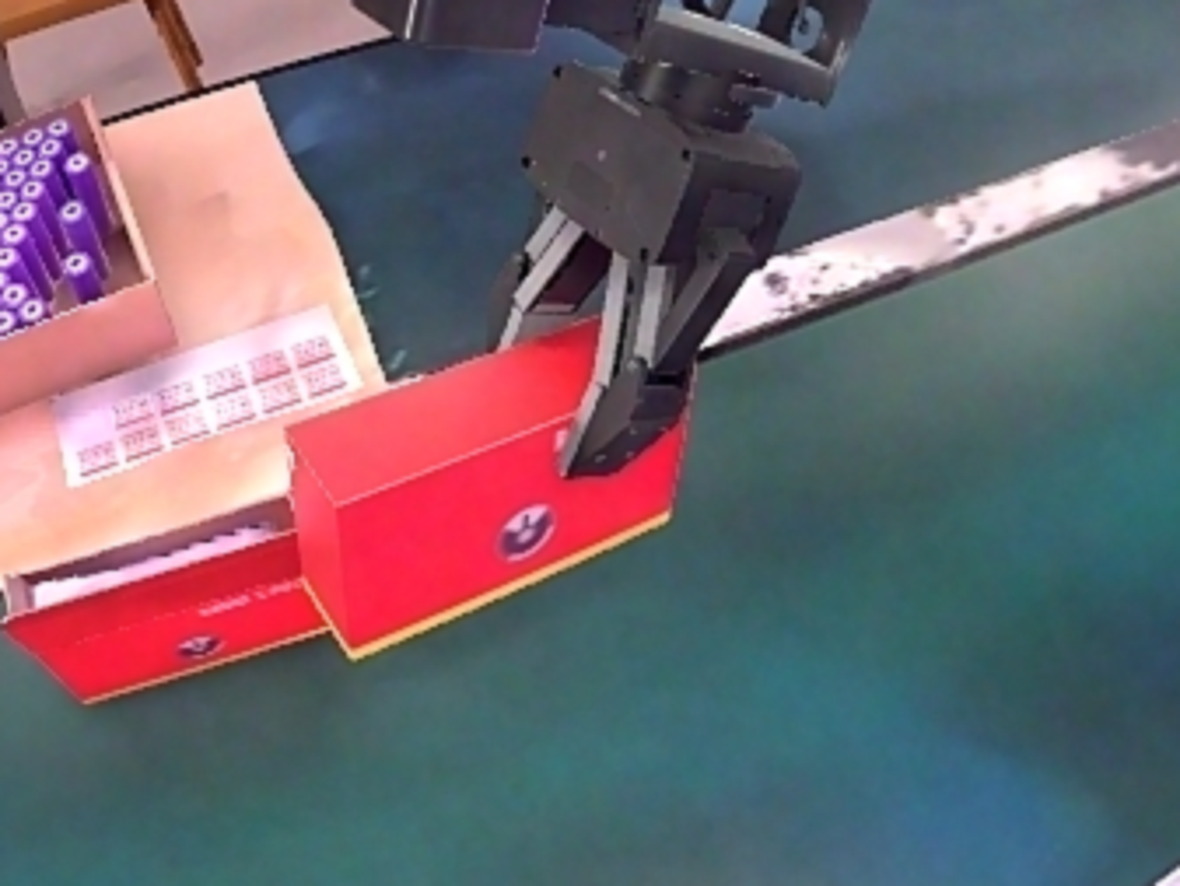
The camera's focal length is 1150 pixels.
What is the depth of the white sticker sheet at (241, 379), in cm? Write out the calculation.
Physical size: about 18.4 cm
Edges: (59, 443), (342, 345)
Size in pixels = sqrt((342 - 59)^2 + (443 - 345)^2) = 299 px
Depth = focal length * physical size / size in pixels = 1150 * 18.4 / 299 = 70.8 cm
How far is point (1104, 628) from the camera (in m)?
0.582
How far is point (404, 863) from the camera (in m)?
0.536
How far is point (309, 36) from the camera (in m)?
1.977
